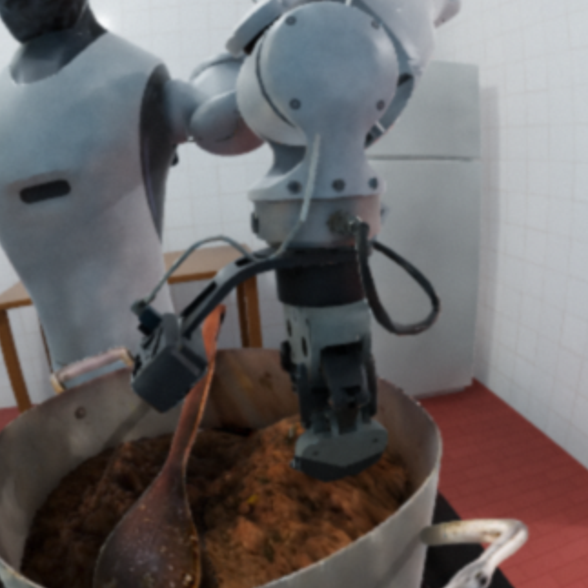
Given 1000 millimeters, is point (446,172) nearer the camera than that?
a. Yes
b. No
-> b. No
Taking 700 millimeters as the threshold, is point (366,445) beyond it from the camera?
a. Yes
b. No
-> b. No
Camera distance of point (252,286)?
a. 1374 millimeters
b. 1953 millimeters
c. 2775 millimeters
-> b. 1953 millimeters
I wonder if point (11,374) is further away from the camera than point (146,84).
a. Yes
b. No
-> a. Yes
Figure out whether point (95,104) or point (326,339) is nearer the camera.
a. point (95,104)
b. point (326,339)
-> b. point (326,339)
